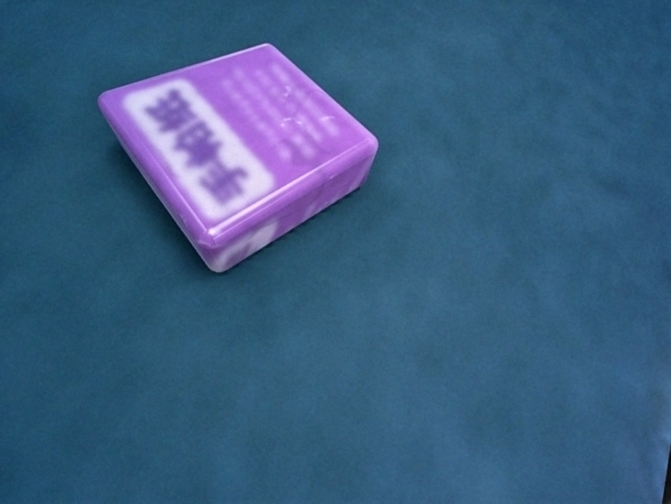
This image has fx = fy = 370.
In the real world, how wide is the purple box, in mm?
Close to 66 mm.
